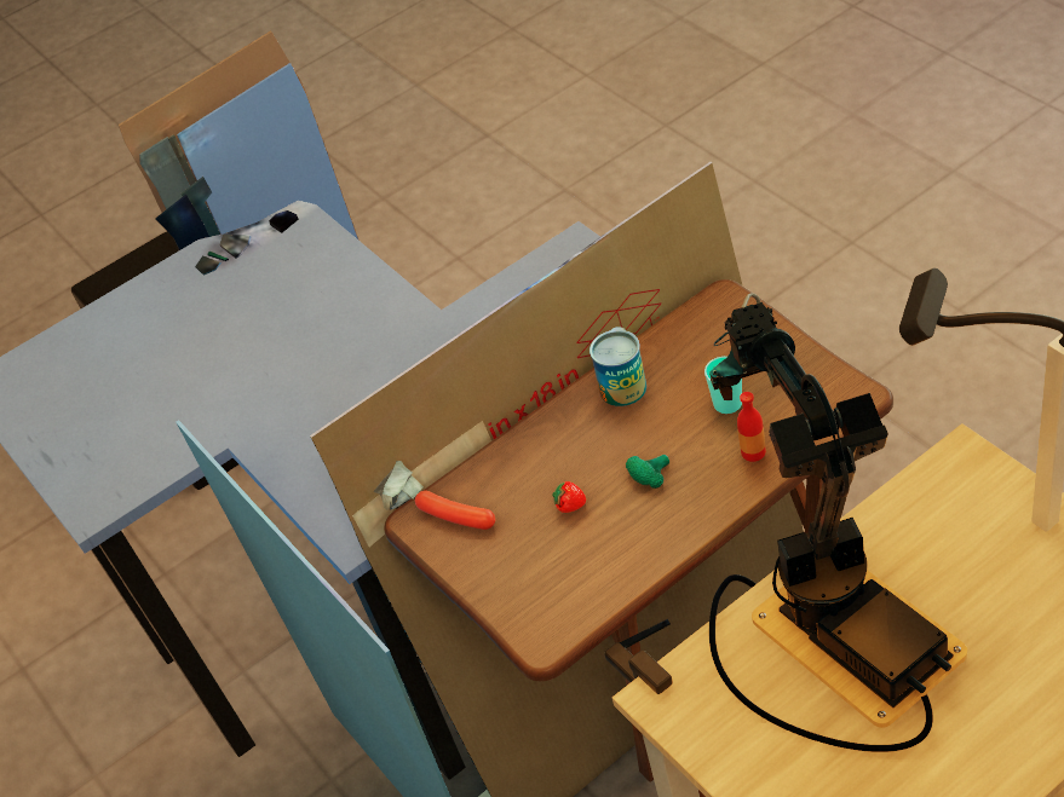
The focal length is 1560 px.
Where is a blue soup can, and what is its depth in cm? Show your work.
Location: (623, 392)
Opposite edges: (598, 385), (645, 375)
Span in pixels = sqrt((645 - 598)^2 + (385 - 375)^2) = 48 px
Actual span ≈ 6.4 cm
Distance = focal length * actual span / span in pixels = 1560 * 6.4 / 48 = 208.0 cm
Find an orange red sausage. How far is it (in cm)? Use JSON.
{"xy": [423, 500], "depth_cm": 198.7}
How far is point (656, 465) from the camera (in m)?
1.980
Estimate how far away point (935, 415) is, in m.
2.908
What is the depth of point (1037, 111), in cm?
342.8
